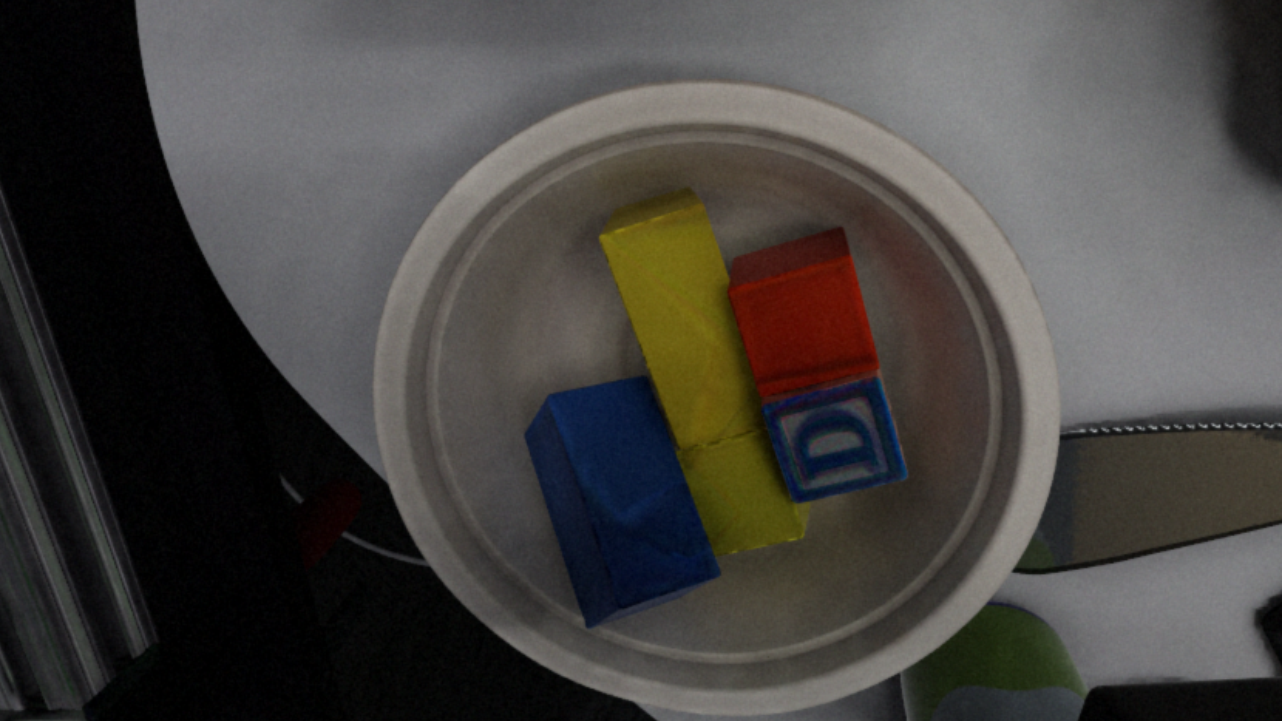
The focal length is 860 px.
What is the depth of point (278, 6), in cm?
23.3
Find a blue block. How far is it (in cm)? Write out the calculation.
Location: (607, 476)
Edges: (580, 387), (655, 606)
Size in pixels = sqrt((655 - 580)**2 + (606 - 387)**2) = 231 px
Actual size ~ 5.9 cm
Depth = focal length * actual size / size in pixels = 860 * 5.9 / 231 = 22.0 cm
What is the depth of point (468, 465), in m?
0.225
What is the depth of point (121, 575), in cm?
30.0
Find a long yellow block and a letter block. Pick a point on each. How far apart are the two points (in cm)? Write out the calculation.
Long yellow block: pixel (698, 389), depth ~ 22.1 cm
Letter block: pixel (847, 431), depth ~ 20.8 cm
Gap across the image ~ 3.6 cm
Depth gap = 22.1 - 20.8 = 1.3 cm
Distance = sqrt(gap across the image**2 + depth gap**2) = sqrt(3.6**2 + 1.3**2) = 3.8 cm
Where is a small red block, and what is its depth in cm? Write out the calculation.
Location: (794, 300)
Edges: (738, 329), (861, 297)
Size in pixels = sqrt((861 - 738)**2 + (329 - 297)**2) = 127 px
Actual size ~ 2.9 cm
Depth = focal length * actual size / size in pixels = 860 * 2.9 / 127 = 19.6 cm
